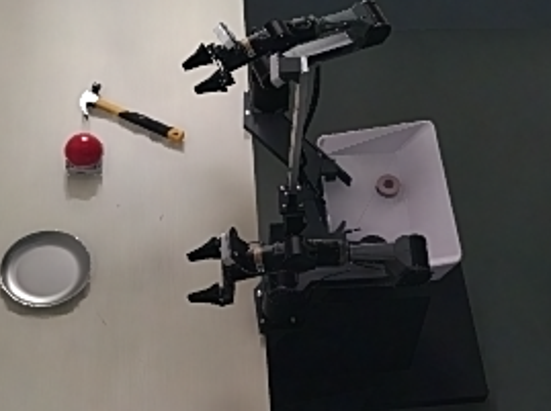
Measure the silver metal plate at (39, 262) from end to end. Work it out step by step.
Actual size ≈ 20.3 cm
Edges: (0, 268), (92, 268)
Size in the image = 92 - 0 = 92 px
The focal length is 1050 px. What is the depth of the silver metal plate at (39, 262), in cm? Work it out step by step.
Distance from the camera = focal length * actual size / size in the image = 1050 * 20.3 / 92 = 231.7 cm
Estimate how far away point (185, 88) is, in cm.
268.8
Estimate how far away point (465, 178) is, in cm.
355.8
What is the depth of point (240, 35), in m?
2.807
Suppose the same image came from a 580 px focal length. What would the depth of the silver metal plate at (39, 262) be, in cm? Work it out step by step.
Distance from the camera = focal length * actual size / size in the image = 580 * 20.3 / 92 = 128.0 cm
